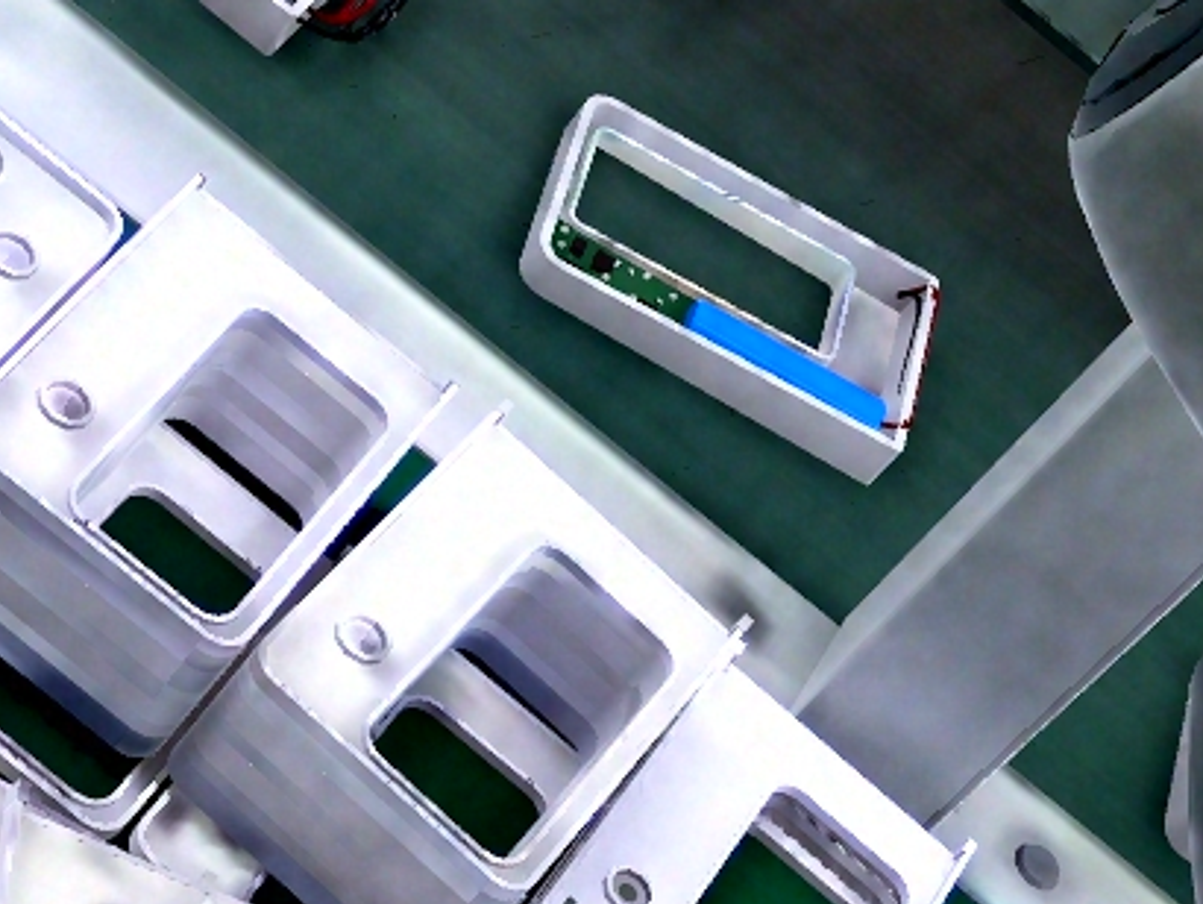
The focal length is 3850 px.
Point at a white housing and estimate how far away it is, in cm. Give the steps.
Pixel: (869, 391)
Edge pixels: (546, 184), (917, 390)
Apparent span = √((917 - 546)² + (390 - 184)²) = 424 px
Real span ≈ 10.0 cm
Distance = focal length × real span / apparent span = 3850 × 10.0 / 424 = 90.8 cm
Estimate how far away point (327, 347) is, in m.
0.756
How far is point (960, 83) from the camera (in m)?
1.005
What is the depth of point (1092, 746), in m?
0.881
